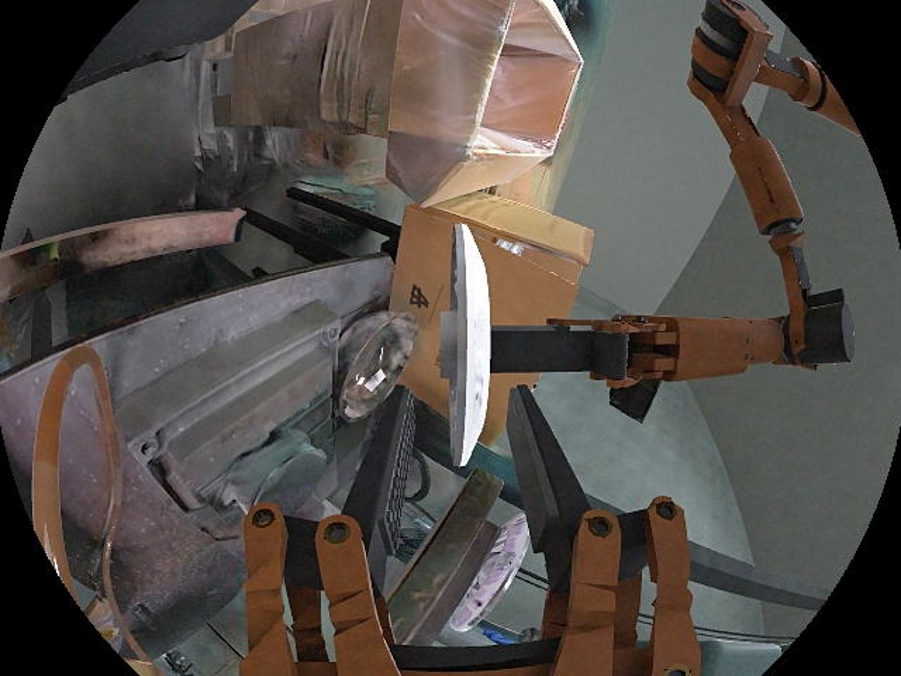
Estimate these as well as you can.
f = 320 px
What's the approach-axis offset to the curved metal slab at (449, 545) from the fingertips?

1.2 inches

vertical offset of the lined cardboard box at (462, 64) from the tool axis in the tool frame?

Up 10.1 inches

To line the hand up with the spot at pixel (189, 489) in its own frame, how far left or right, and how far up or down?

Left 11.5 inches, then down 6.7 inches

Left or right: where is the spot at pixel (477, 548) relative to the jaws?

Right

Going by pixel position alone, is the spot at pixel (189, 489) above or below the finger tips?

Below

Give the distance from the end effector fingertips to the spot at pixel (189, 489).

13.4 inches

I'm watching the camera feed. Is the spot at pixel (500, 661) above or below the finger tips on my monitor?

Below

